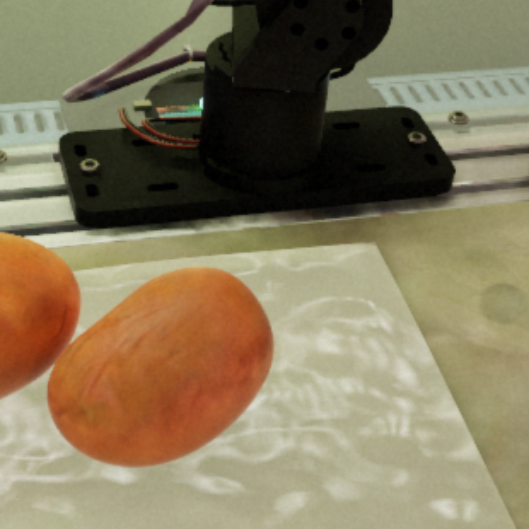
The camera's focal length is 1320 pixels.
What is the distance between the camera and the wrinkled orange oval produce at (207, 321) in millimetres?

approximately 499 mm

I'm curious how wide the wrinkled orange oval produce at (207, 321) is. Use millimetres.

approximately 63 mm

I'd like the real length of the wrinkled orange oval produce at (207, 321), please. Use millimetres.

approximately 90 mm

